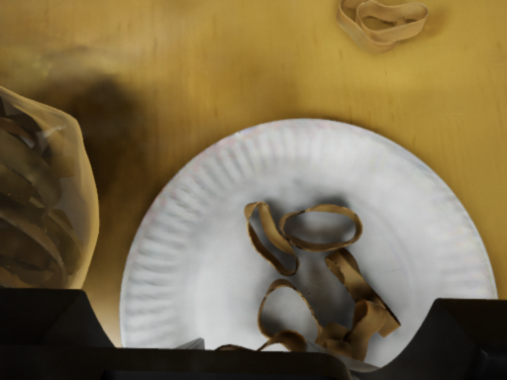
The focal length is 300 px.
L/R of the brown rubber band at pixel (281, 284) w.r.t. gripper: Right
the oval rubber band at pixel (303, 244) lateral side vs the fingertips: Right
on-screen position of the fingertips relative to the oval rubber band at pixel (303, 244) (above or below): Below
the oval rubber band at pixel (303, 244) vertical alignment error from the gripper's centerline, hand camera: Up 23 mm
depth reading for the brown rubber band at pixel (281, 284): 181 mm
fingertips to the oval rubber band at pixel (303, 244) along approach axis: 54 mm
